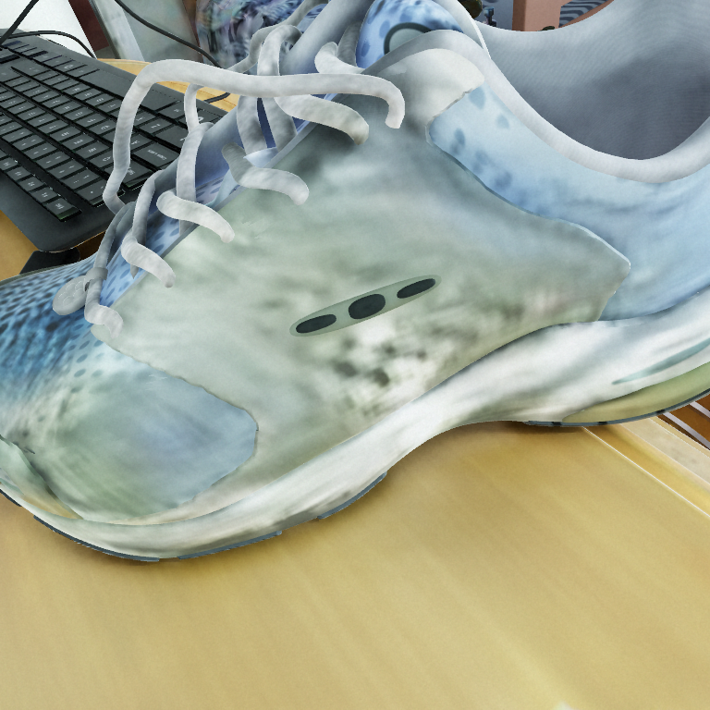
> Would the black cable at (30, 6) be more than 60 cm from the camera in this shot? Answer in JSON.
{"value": false}
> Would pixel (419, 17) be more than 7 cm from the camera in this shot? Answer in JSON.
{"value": true}
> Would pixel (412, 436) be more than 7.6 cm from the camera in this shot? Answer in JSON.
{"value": true}
